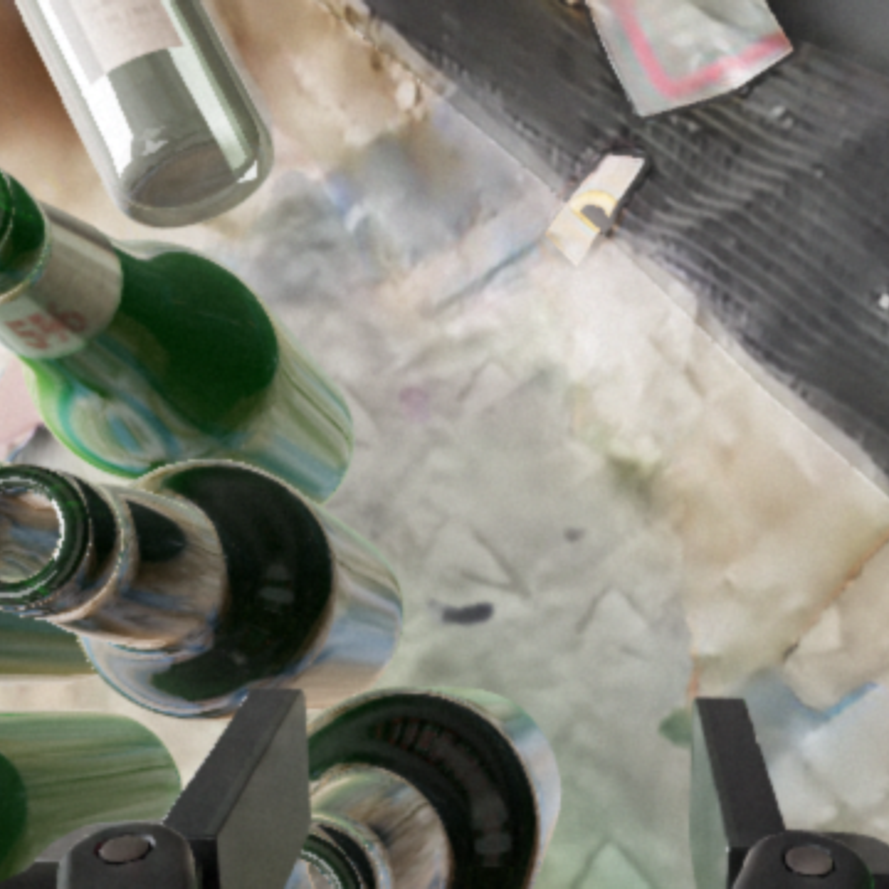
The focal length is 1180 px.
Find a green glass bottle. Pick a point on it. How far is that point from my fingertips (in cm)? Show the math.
Where the fingertips would meet: pixel (500, 748), depth ≈ 16.2 cm
Green glass bottle: pixel (183, 359), depth ≈ 30.2 cm
Forward = object depth - fingertip depth = 30.2 - 16.2 = 14.0 cm
Right of the fingertips ≈ -8.8 cm
Down from the fingertips ≈ -6.4 cm
Total distance = sqrt(forward^2 + right^2 + down^2) = sqrt(14.0^2 + (-8.8)^2 + (-6.4)^2) = 17.7 cm
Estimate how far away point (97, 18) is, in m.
0.44
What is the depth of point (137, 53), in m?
0.43
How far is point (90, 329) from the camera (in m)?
0.27
